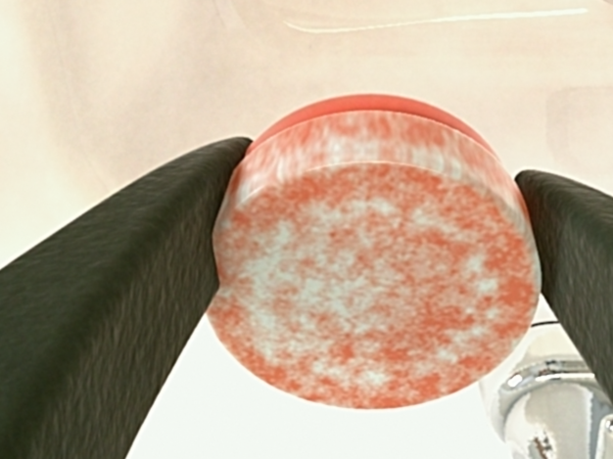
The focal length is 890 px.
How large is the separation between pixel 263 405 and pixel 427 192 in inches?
9.07

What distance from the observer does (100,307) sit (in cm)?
9.2

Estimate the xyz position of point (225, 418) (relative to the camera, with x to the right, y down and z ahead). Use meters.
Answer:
(-0.030, 0.070, 0.340)

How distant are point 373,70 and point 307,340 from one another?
256 mm

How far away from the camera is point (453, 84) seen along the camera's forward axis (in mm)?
370

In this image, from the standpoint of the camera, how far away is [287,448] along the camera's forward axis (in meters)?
0.350

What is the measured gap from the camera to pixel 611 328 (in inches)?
4.26

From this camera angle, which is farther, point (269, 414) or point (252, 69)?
point (252, 69)

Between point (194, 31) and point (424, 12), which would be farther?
point (424, 12)

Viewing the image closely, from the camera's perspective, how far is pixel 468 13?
1.226ft

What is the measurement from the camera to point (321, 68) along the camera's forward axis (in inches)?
14.84

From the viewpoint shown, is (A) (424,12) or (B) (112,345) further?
(A) (424,12)

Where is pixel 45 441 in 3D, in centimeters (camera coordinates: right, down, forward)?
(-2.2, 1.8, 7.8)

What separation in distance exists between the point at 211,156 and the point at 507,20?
277mm

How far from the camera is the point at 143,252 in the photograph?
103mm

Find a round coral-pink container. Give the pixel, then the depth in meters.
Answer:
(321, 251), 0.125 meters

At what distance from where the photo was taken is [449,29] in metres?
0.376

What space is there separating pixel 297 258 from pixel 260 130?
0.230m
